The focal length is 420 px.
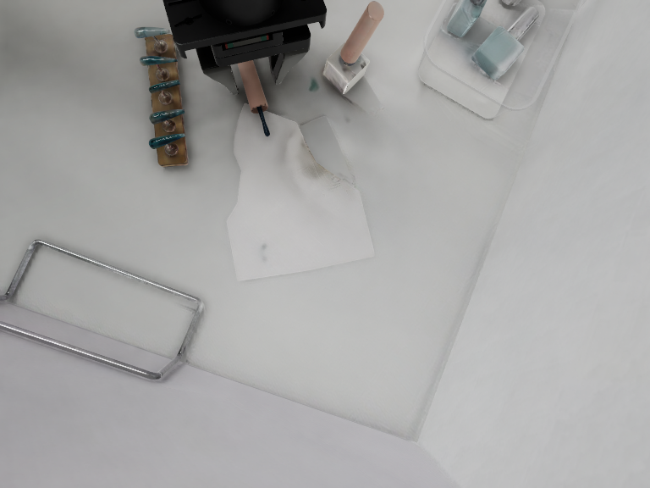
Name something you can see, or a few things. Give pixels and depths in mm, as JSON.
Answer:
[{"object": "white paper tissue", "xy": [289, 195], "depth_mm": 373}, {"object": "white polish bottle", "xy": [344, 79], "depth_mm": 363}, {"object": "light blue bottle", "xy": [498, 63], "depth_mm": 386}, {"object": "metal wire stand", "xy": [50, 340], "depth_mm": 272}, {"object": "wooden strip", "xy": [172, 143], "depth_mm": 353}, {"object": "peach handled nail polish brush", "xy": [251, 85], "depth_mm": 362}]

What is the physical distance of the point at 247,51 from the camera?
0.284m

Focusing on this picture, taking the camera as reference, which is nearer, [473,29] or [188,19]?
[188,19]

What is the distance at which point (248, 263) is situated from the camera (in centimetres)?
36.4

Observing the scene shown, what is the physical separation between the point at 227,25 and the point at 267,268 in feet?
0.616

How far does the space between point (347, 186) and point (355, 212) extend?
2.4 centimetres

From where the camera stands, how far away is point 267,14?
268 mm

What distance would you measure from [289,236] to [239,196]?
56 mm

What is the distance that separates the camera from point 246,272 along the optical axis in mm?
363

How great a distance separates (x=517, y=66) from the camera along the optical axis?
1.348 ft

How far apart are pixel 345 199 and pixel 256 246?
0.089 meters

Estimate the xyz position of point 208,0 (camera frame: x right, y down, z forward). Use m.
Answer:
(-0.071, -0.148, 0.255)

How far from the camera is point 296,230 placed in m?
0.371

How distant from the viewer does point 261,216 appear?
36.8cm

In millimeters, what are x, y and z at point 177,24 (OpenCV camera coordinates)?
(-94, -139, 267)

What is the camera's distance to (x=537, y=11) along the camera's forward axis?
15.68 inches

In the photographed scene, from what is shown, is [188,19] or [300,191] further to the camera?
[300,191]

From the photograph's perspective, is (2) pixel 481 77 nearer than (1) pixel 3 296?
No
